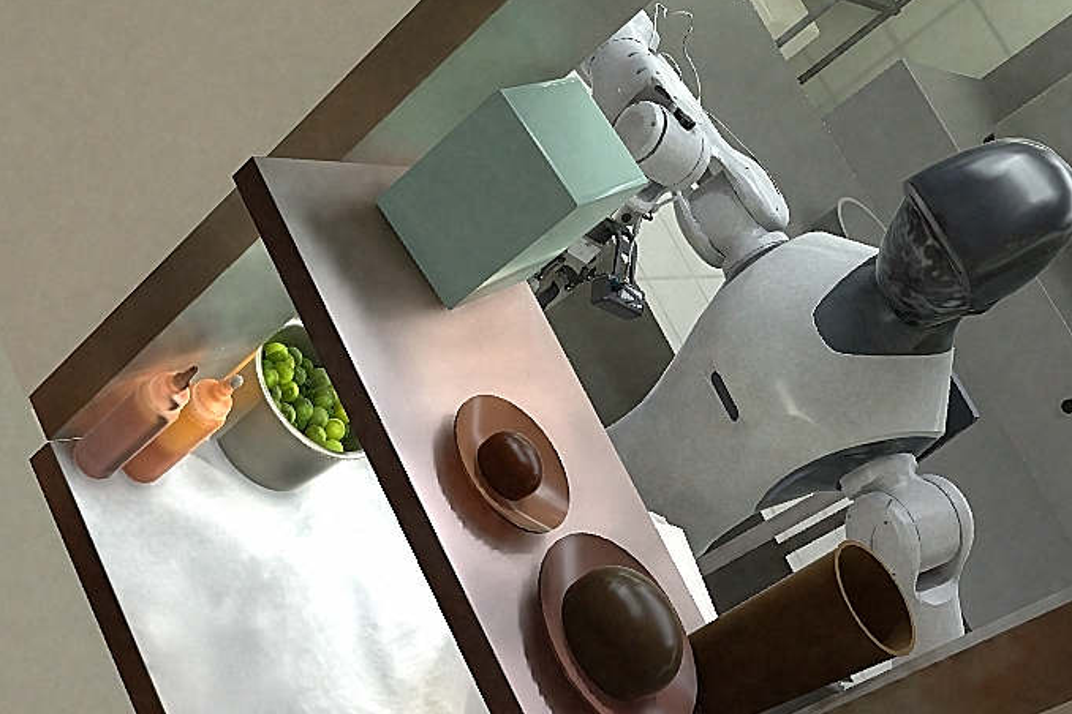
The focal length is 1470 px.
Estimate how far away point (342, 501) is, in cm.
175.3
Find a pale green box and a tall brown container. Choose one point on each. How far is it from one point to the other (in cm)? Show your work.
Pale green box: at (552, 144), depth ≈ 113.8 cm
Tall brown container: at (753, 657), depth ≈ 112.6 cm
Gap in the image plane ≈ 42.3 cm
Depth gap = 113.8 - 112.6 = 1.2 cm
Total distance = √(gap in the image plane² + depth gap²) = √(42.3² + 1.2²) = 42.3 cm
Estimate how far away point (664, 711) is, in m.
1.117
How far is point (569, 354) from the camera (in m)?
3.557
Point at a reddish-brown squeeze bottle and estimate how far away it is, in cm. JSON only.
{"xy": [162, 397], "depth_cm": 142.5}
